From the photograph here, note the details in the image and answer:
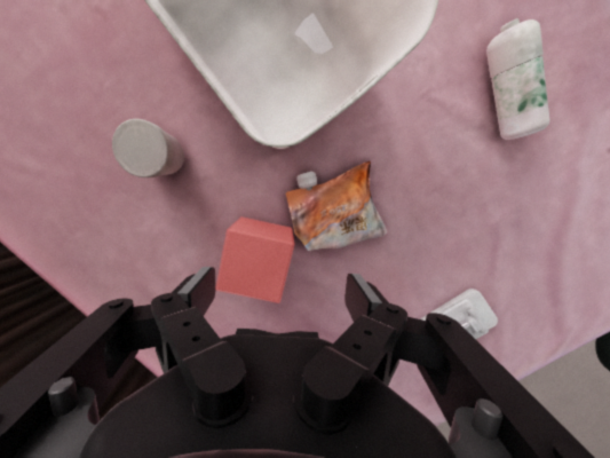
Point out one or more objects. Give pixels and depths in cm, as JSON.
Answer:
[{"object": "white round jar", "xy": [177, 165], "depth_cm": 24.5}, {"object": "red block", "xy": [254, 262], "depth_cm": 22.4}, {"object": "orange pouch", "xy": [325, 205], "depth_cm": 26.0}]

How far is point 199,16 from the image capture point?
0.226 m

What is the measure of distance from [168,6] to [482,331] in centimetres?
55.0

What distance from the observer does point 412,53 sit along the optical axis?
26.2cm

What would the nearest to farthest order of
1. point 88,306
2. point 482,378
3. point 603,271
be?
point 482,378
point 88,306
point 603,271

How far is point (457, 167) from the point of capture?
298 millimetres

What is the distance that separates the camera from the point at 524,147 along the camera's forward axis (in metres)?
0.301

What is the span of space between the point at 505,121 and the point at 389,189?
134 millimetres

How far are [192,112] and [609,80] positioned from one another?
1.561 ft

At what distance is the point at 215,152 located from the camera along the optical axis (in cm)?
26.1

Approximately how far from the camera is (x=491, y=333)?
0.364m

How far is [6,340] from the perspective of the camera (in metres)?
0.239

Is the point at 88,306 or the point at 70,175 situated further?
the point at 88,306

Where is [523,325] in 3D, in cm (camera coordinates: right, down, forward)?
(31.2, 14.0, 36.5)

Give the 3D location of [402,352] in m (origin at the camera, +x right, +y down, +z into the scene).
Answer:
(0.040, 0.052, 0.101)

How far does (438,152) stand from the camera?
291 millimetres

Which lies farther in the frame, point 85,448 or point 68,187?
point 68,187

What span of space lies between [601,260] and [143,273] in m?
0.624
